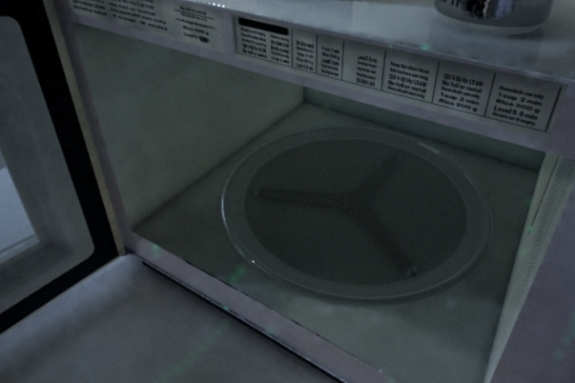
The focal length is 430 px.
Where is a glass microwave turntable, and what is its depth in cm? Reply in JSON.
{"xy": [392, 188], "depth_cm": 51.6}
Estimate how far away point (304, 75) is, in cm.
23.6
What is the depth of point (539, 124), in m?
0.182
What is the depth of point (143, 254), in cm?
45.7
